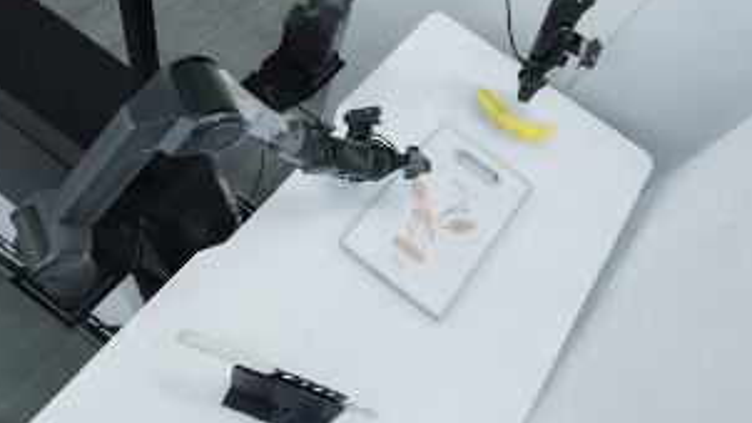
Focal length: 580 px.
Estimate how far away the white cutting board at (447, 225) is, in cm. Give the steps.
Real size ≈ 22.2 cm
Edges: (391, 181), (487, 256)
Size in the image = √((487 - 391)² + (256 - 181)²) = 122 px
Depth = focal length · real size / size in the image = 580 · 22.2 / 122 = 105.5 cm
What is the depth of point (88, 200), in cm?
67.2
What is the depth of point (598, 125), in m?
1.27
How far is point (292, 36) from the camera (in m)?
1.08
